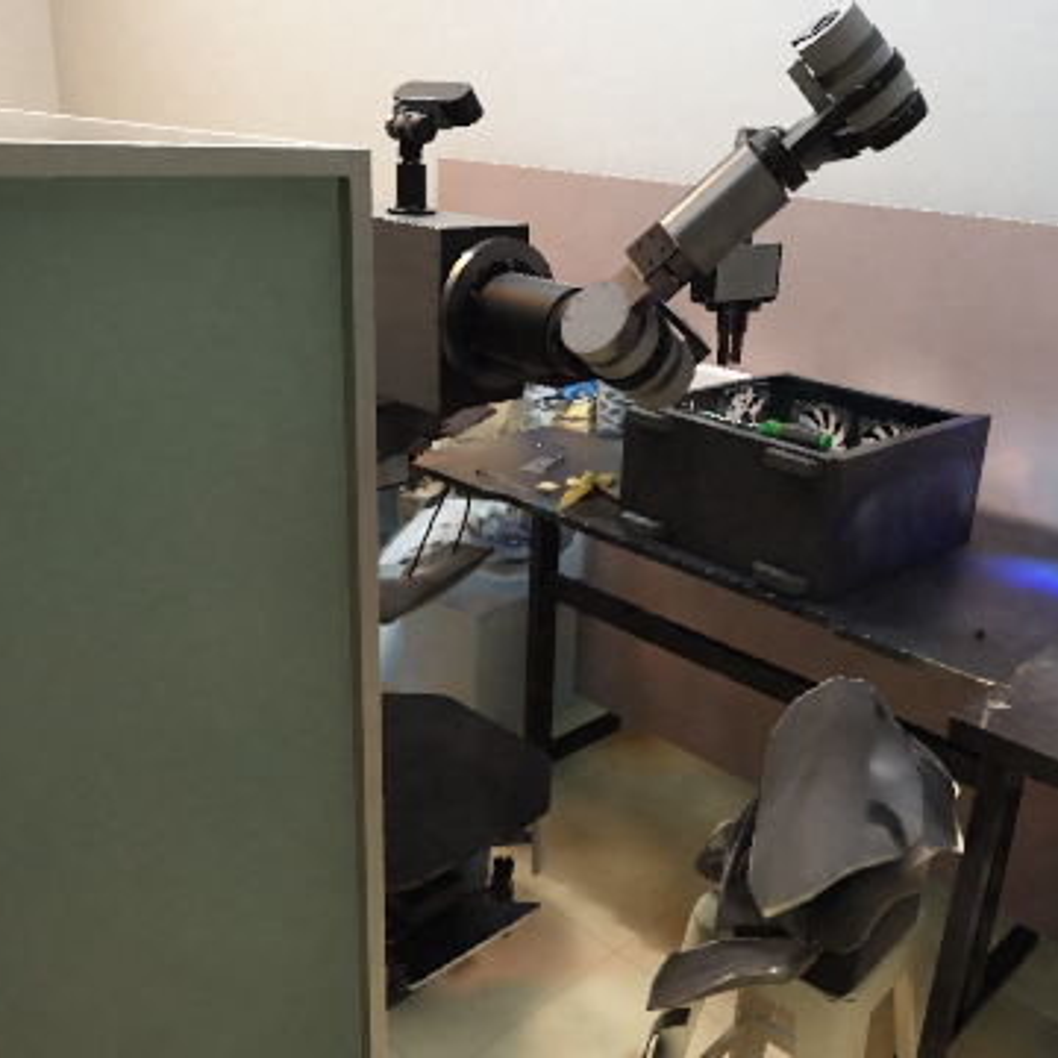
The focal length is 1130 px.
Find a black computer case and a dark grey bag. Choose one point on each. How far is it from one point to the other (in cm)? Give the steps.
Black computer case: at (871, 524), depth ≈ 160.0 cm
Dark grey bag: at (818, 915), depth ≈ 113.6 cm
Difference across the image ≈ 42.6 cm
Depth difference = 160.0 - 113.6 = 46.4 cm
Straight-line distance = √(difference across the image² + depth difference²) = √(42.6² + 46.4²) = 63.0 cm
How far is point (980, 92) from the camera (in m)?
1.845
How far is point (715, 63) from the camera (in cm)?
217.8
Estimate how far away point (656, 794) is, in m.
2.453
